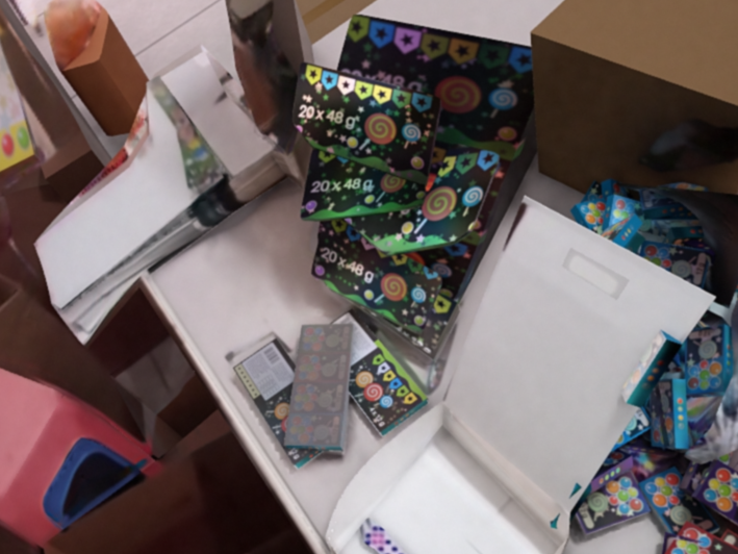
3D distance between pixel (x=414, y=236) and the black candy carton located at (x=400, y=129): 15.0 cm
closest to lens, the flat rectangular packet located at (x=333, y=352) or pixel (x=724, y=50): pixel (x=724, y=50)
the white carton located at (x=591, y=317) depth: 73.6 cm
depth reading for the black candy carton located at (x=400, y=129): 100.1 cm
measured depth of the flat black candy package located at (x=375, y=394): 99.0 cm
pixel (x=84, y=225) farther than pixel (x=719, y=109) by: 47.4 cm
